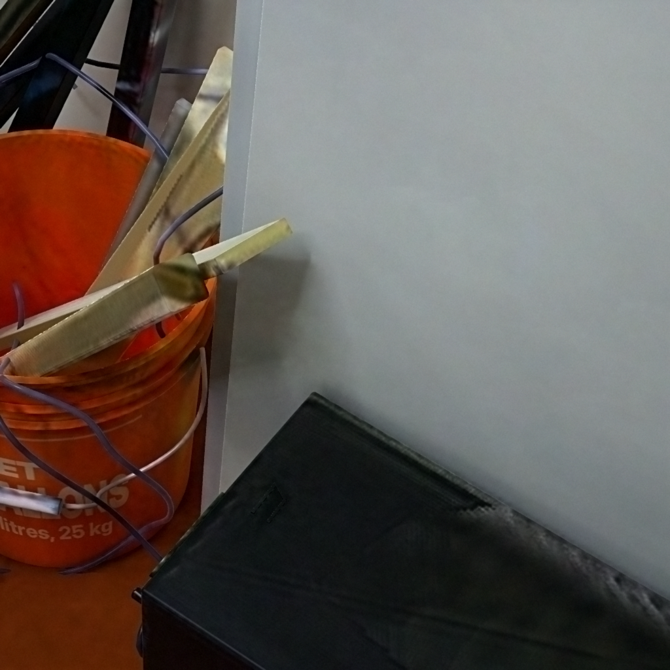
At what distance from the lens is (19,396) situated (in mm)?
1177

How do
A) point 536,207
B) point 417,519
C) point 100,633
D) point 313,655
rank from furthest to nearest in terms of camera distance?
point 100,633, point 417,519, point 313,655, point 536,207

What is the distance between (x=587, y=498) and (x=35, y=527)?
0.62 m

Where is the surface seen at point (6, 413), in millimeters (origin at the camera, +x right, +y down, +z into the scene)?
(-283, 68, 1201)

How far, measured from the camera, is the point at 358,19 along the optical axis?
806 mm

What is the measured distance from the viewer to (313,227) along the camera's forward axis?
950mm

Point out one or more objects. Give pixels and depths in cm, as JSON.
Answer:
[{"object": "slat", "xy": [248, 245], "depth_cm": 90.8}]

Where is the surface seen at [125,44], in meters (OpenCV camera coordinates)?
(-0.190, -0.264, 1.267)

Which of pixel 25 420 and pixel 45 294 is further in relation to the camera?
pixel 45 294

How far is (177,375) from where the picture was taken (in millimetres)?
1257

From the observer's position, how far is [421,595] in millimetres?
958

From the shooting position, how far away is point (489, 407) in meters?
0.98

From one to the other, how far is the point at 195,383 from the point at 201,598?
16.88 inches

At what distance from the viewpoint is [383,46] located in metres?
0.81

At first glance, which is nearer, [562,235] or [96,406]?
[562,235]

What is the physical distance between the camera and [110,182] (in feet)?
4.51

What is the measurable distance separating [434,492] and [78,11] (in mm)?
574

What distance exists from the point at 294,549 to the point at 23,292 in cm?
63.0
